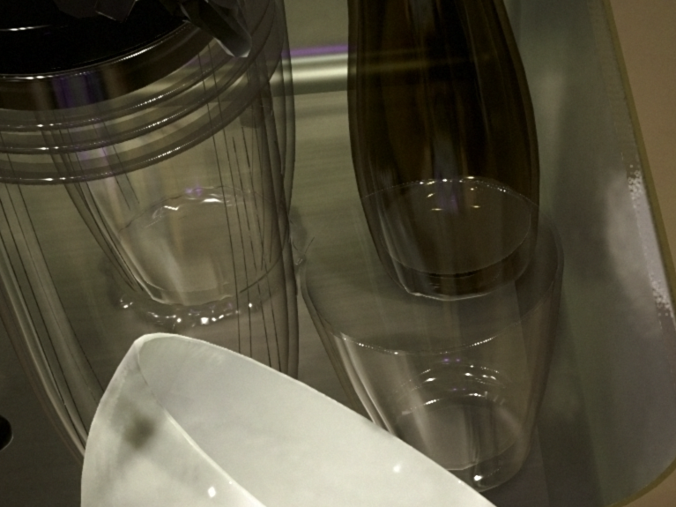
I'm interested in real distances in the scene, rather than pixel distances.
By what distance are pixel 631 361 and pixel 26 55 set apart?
174 millimetres

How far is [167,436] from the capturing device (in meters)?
0.508

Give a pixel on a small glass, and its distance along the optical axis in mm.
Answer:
(460, 347), 609 mm

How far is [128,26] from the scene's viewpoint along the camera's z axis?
0.533m

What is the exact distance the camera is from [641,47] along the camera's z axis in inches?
20.76

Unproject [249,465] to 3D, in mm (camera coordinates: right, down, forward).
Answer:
(-25, 60, 627)

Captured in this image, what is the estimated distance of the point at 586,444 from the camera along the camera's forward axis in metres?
0.669

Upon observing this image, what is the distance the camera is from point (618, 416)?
60.5cm

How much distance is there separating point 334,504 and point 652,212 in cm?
18.8

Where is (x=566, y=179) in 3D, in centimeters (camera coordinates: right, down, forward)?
(7.2, -2.3, 69.7)

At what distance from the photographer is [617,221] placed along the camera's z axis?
58.9 cm

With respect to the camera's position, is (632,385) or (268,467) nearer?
(632,385)

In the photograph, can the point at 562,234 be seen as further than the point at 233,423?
Yes

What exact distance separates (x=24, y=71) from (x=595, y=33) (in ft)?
0.471

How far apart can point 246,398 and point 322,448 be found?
29 mm

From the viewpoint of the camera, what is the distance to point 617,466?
61.1 cm

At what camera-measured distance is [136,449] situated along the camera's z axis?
51.5cm

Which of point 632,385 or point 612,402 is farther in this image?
point 612,402
